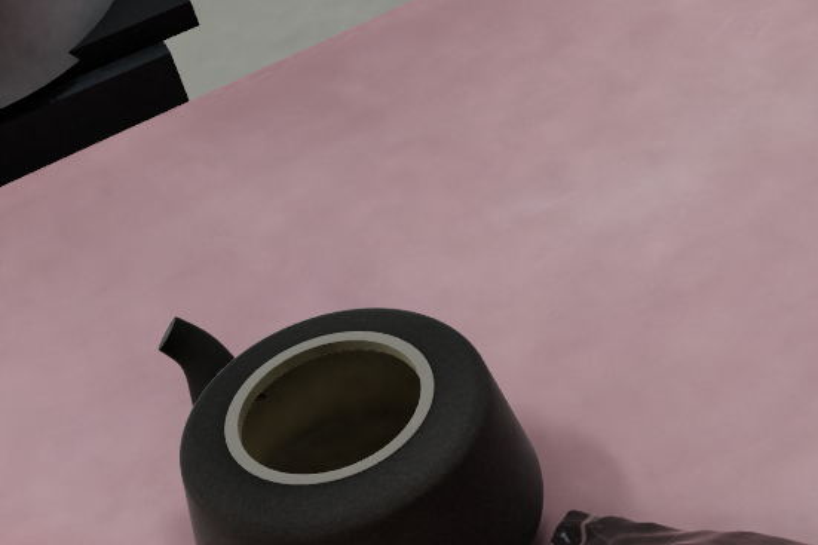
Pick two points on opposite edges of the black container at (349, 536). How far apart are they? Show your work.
Real span ≈ 9.4 cm
Edges: (187, 503), (531, 443)
Apparent span = √((531 - 187)² + (503 - 443)²) = 349 px
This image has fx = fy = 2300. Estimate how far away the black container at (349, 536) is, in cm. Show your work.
Distance from the camera = focal length · real span / apparent span = 2300 · 9.4 / 349 = 61.9 cm
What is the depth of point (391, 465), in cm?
59.5
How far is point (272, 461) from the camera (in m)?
0.674
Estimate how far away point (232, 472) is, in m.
0.606
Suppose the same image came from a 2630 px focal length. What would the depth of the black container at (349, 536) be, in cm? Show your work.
Distance from the camera = focal length · real span / apparent span = 2630 · 9.4 / 349 = 70.8 cm
